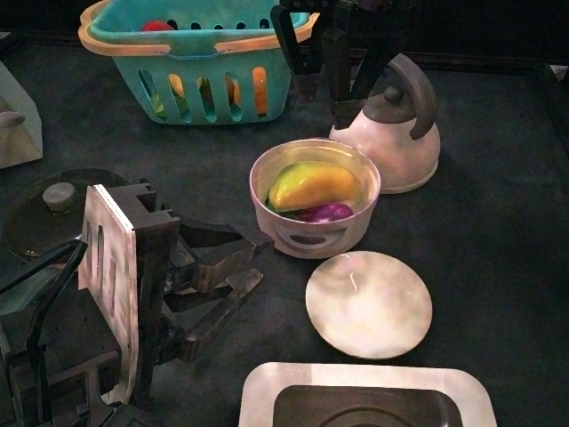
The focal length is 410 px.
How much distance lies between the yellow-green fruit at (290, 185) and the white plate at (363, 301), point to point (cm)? 11.5 cm.
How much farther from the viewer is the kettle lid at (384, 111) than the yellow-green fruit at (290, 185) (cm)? 5.6 cm.
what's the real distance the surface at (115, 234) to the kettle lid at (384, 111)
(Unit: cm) 31.1 cm.
